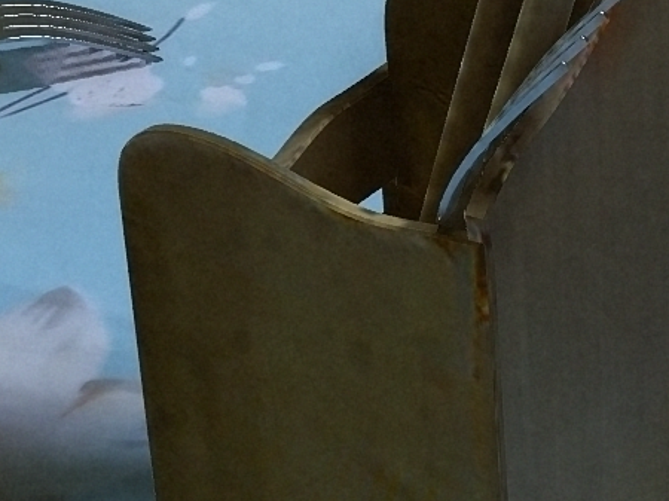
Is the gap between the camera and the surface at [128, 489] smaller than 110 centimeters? yes
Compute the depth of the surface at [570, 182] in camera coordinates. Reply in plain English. In this image, the depth of the surface at [570, 182] is roughly 50.4 centimeters.
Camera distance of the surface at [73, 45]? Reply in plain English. In this image, the depth of the surface at [73, 45] is roughly 87.7 centimeters.
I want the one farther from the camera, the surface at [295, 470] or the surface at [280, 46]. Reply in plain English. Between the surface at [295, 470] and the surface at [280, 46], the object deeper in the scene is the surface at [280, 46].
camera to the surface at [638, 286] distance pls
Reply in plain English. In this image, the depth of the surface at [638, 286] is roughly 53.1 centimeters.
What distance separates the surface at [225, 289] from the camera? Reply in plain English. From the lens, the surface at [225, 289] is about 52.8 centimeters away.
